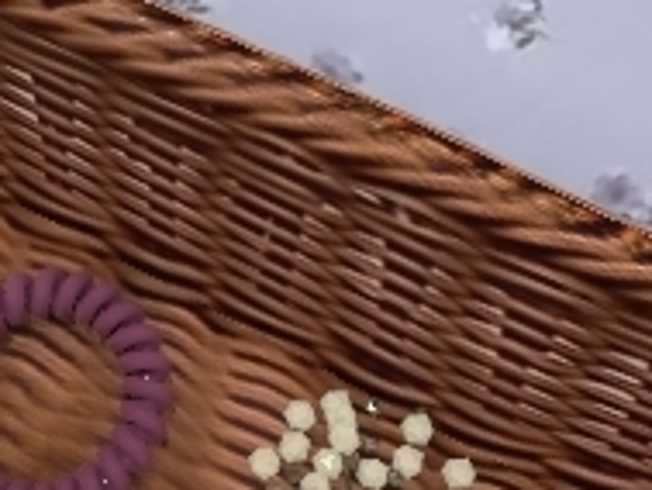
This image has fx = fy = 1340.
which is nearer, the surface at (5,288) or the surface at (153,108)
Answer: Depth-wise, of the surface at (5,288) and the surface at (153,108), the nearer is the surface at (153,108).
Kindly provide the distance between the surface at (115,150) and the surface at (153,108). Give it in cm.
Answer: The distance separating the surface at (115,150) and the surface at (153,108) is roughly 1.8 centimetres.
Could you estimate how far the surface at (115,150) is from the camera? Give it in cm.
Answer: The depth of the surface at (115,150) is 24.4 centimetres.
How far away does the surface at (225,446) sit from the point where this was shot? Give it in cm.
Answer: In camera coordinates, the surface at (225,446) has a depth of 25.8 centimetres.
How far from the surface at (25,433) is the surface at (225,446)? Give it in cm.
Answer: The estimated distance from the surface at (25,433) to the surface at (225,446) is 3.9 centimetres.
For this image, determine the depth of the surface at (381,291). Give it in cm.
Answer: The surface at (381,291) is at a depth of 23.9 centimetres.
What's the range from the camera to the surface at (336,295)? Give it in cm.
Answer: From where the picture was taken, the surface at (336,295) is about 24.5 centimetres away.
